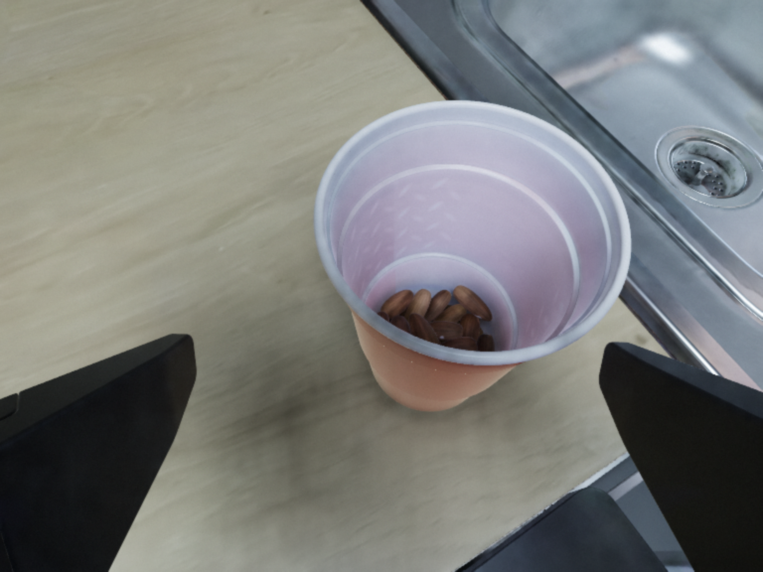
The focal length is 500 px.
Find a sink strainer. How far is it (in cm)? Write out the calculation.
Position in the image: (711, 177)
Edges: (696, 191), (719, 145)
Apparent size = sqrt((719 - 696)^2 + (191 - 145)^2) = 51 px
Real size: about 5.8 cm
Depth = focal length * real size / apparent size = 500 * 5.8 / 51 = 56.9 cm
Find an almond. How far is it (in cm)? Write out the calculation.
Position in the image: (482, 312)
Edges: (456, 287), (490, 320)
Apparent size = sqrt((490 - 456)^2 + (320 - 287)^2) = 47 px
Real size: about 2.3 cm
Depth = focal length * real size / apparent size = 500 * 2.3 / 47 = 24.5 cm
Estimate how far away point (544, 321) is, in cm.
19.0
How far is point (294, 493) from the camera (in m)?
0.228
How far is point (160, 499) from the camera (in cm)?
22.5
